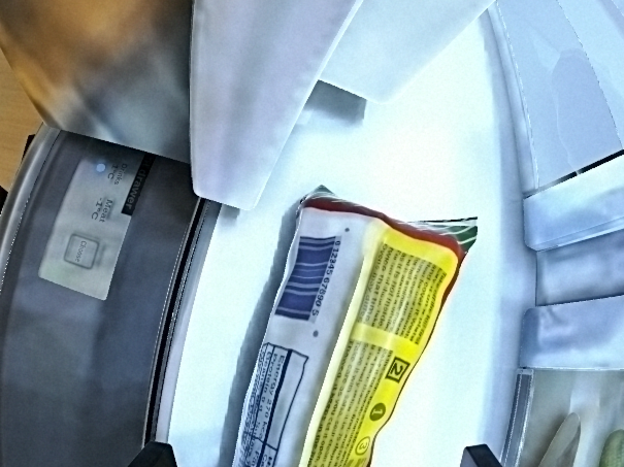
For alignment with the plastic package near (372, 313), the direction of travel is right.
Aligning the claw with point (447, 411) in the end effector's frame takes 7 cm to the right and 2 cm down.
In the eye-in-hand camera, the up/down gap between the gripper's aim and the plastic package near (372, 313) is 5 cm up.
